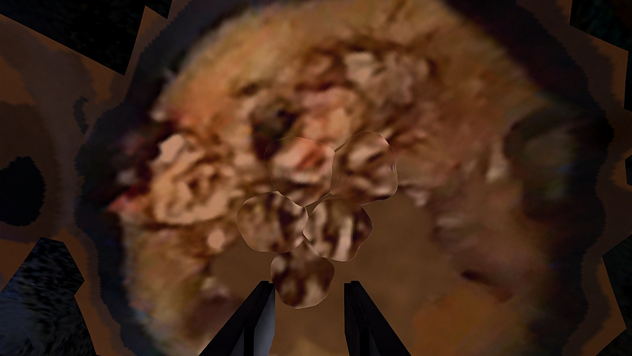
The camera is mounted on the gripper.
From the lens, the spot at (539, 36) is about 89mm away.
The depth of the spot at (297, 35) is 100mm.
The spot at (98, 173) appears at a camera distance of 103mm.
